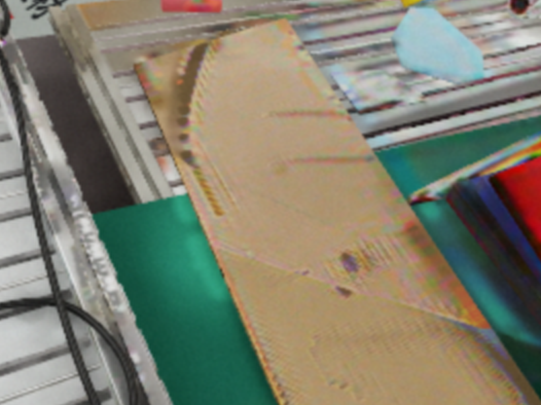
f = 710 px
Depth reading at the cardboard sheet at (268,175)? Roughly is fine.
69 centimetres
which one is more distant the surface at (188,107) or the surface at (169,274)
the surface at (188,107)
If you measured straight from the surface at (437,268) to the cardboard sheet at (268,175) with a ruler, what would you get? Roughly is fine.
18 centimetres
Depth comparison between the surface at (513,262) and the surface at (62,352): which is farther?
the surface at (513,262)
How far into the scene is the surface at (529,373), counting from the camera? Roughly is fine.
61 centimetres
